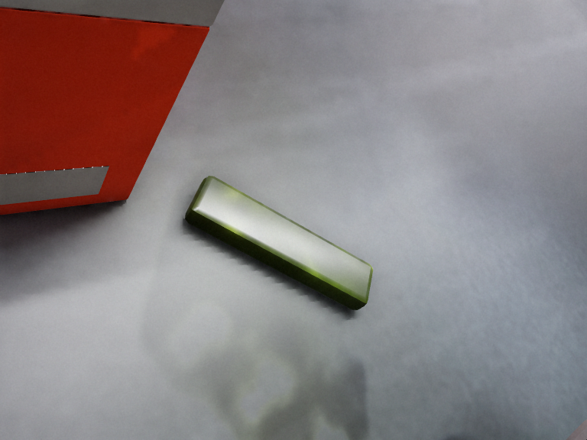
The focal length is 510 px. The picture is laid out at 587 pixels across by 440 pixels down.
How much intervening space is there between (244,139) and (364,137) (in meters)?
0.079

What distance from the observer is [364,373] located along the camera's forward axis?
212mm

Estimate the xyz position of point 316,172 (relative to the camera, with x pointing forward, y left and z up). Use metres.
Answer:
(0.257, -0.012, 0.024)

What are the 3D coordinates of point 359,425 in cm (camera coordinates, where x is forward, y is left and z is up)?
(19.9, -2.6, -8.0)

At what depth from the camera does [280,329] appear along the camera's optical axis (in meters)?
0.202

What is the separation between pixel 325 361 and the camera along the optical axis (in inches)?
8.08

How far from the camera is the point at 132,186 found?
188mm

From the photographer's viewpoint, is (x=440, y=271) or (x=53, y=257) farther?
(x=440, y=271)

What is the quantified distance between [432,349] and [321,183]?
0.310 feet

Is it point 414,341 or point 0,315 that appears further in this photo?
point 414,341

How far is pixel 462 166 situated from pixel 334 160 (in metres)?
0.105

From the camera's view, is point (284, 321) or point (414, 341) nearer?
point (284, 321)

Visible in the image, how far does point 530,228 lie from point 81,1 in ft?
0.991

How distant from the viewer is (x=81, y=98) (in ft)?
0.443

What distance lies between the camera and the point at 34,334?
0.158m

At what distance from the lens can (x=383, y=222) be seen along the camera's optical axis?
0.263 metres

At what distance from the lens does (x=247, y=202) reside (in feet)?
0.689

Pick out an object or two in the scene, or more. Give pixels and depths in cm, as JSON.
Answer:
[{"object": "small green block", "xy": [244, 218], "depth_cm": 20.6}]
